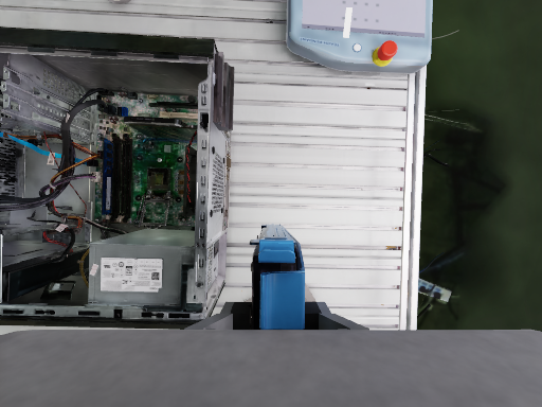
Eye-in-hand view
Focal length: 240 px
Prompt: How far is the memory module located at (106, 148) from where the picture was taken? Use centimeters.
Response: 42.0 centimeters

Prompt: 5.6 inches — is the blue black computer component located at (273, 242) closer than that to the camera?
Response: yes

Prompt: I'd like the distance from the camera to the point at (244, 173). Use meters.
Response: 0.471 meters

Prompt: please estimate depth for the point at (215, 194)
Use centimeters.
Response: 33.6 centimeters

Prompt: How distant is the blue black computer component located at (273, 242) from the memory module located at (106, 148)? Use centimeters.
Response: 43.9 centimeters

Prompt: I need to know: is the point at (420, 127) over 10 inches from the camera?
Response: yes

